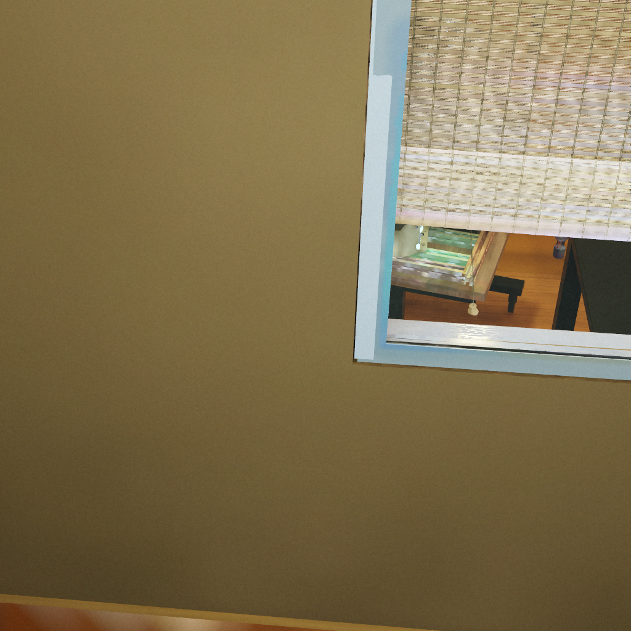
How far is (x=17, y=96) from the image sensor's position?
2171mm

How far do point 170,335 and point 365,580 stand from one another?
0.96 meters

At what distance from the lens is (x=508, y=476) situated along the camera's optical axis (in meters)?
2.68

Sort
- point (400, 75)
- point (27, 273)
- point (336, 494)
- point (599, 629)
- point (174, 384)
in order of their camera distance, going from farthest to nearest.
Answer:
point (599, 629) > point (336, 494) > point (174, 384) > point (27, 273) > point (400, 75)

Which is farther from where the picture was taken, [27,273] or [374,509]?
[374,509]

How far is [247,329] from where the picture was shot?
247.4cm

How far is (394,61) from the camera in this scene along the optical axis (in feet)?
6.74

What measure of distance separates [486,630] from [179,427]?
1.11 m

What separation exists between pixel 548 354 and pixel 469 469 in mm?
408

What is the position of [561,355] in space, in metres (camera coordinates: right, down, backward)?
(0.570, 0.092, -2.440)

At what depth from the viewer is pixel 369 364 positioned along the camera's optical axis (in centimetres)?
251.0

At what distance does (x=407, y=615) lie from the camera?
3.03 metres

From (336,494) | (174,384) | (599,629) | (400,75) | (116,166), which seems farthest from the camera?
(599,629)

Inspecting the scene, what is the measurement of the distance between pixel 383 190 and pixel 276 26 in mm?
413

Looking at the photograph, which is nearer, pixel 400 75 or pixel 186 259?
pixel 400 75

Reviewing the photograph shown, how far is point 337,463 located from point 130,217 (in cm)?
84.8

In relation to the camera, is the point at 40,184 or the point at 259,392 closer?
the point at 40,184

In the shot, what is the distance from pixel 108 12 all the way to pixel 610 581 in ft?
6.46

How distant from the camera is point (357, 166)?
219.7 cm

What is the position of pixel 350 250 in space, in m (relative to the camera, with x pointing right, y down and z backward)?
(0.077, -0.144, -2.320)

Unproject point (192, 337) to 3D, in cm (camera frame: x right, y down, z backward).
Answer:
(-29.3, 5.2, -250.2)

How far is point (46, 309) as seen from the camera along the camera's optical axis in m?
2.49

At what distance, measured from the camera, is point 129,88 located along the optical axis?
2.14 m
